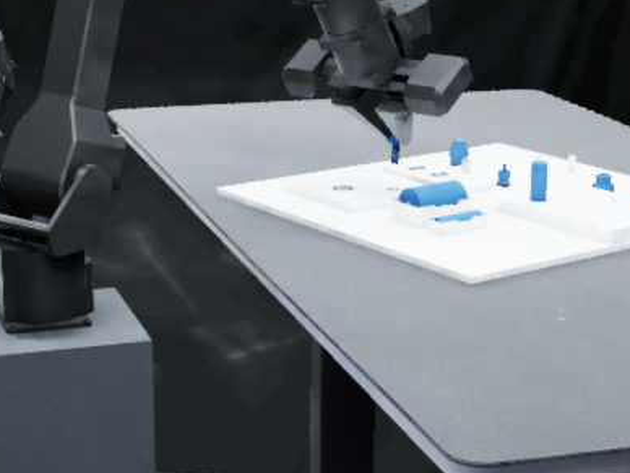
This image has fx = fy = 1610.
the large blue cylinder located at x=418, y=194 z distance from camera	1.47 meters
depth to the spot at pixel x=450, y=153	1.72 meters
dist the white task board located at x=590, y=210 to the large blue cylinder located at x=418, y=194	0.16 meters
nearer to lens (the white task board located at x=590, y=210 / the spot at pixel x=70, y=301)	The spot at pixel x=70, y=301
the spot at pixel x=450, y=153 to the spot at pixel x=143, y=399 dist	0.63 meters
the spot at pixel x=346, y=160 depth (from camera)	1.78 meters
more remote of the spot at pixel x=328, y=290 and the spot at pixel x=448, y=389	The spot at pixel x=328, y=290
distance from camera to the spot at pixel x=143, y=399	1.20 meters
